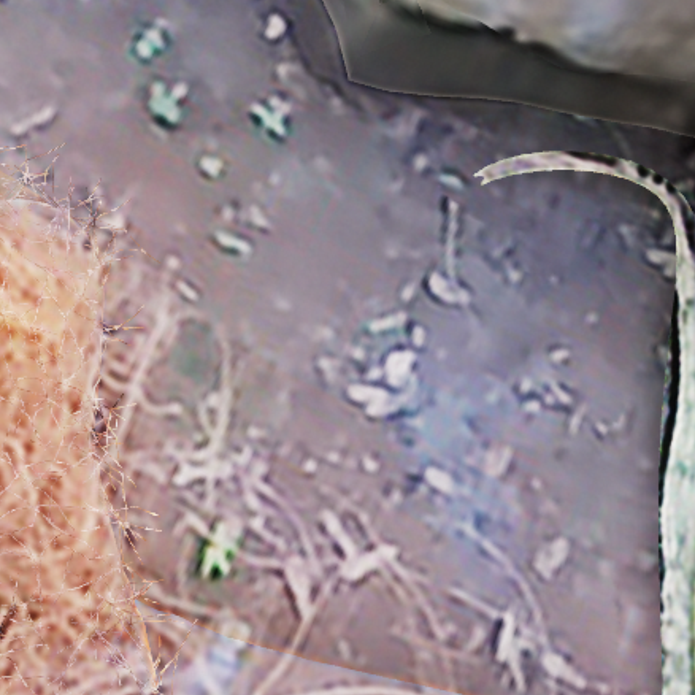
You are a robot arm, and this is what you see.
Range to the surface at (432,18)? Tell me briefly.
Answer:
Roughly 607 millimeters.
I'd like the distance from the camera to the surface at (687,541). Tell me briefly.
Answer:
Estimated at 576 millimeters.
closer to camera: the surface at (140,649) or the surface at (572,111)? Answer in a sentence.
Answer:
The surface at (140,649) is closer to the camera.
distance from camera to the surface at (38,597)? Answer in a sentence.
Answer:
Its depth is about 463 millimeters.
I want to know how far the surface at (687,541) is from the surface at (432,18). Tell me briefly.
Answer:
Estimated: 192 millimeters.
